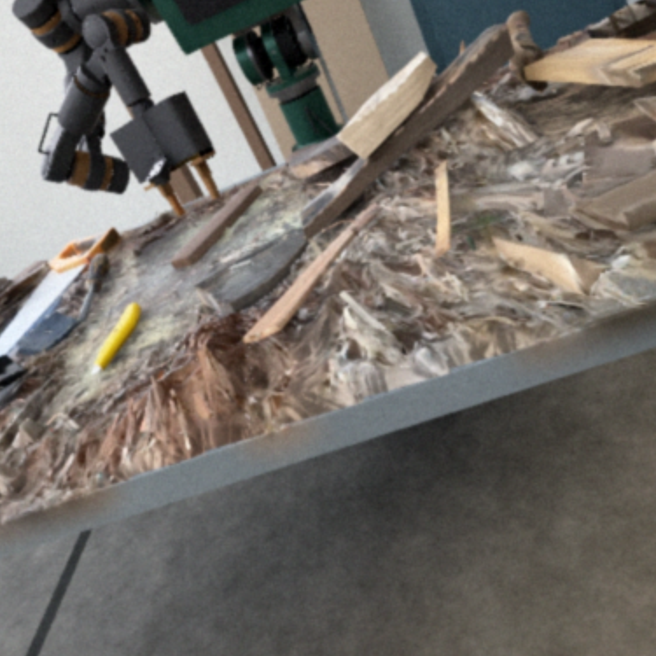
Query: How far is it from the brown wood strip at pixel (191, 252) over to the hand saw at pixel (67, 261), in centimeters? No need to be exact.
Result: Somewhere around 36 cm.
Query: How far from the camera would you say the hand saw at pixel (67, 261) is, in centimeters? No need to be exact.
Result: It's 117 cm away.
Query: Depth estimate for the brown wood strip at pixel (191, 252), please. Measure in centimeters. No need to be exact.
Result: Its depth is about 96 cm.
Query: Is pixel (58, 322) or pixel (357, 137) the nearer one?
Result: Pixel (357, 137), by the look of it.
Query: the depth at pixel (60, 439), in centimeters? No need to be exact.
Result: Its depth is about 66 cm.
